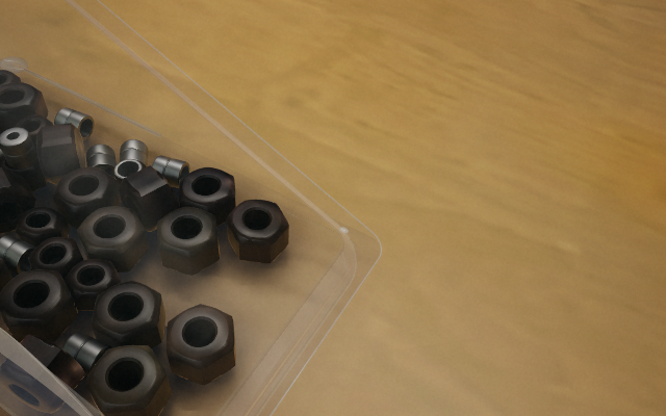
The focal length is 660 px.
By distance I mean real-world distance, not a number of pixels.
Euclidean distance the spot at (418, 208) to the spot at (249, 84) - 0.088 metres.
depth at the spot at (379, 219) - 0.219 metres.
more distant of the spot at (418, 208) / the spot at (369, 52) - The spot at (369, 52).
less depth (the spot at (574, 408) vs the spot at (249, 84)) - The spot at (574, 408).
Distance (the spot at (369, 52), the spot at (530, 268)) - 0.120 metres.
